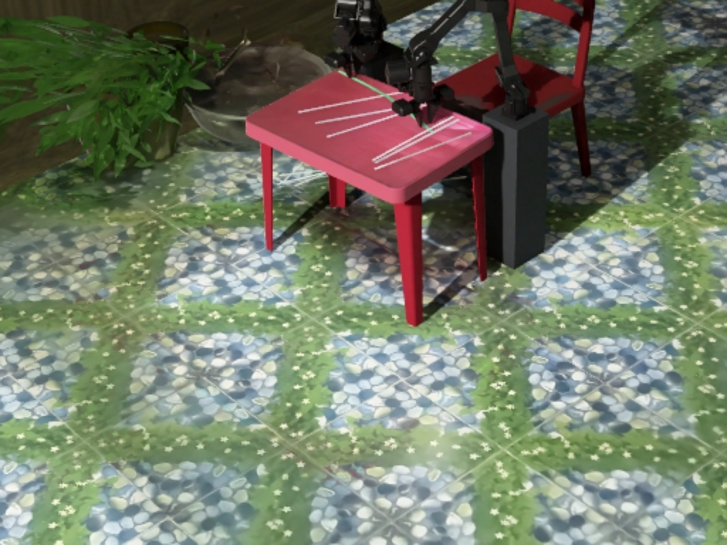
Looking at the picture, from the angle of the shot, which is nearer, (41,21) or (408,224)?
(408,224)

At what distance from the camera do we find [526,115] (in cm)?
451.0

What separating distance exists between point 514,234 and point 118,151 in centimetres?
145.8

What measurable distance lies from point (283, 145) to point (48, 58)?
0.98 meters

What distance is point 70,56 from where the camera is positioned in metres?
5.15

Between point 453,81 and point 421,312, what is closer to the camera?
point 421,312

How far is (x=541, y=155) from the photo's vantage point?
4577mm

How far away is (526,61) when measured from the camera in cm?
510.4

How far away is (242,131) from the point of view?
5313mm

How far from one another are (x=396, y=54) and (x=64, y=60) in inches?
42.69

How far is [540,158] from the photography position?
180.23 inches

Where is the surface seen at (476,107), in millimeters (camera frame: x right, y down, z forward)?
(361, -529, 4866)

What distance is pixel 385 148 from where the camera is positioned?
438.5 cm

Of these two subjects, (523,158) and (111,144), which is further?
(111,144)

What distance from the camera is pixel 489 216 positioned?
15.445 ft

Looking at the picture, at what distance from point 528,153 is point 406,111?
1.350ft

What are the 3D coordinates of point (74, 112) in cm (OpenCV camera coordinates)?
(-93.8, -51.9, 494.3)
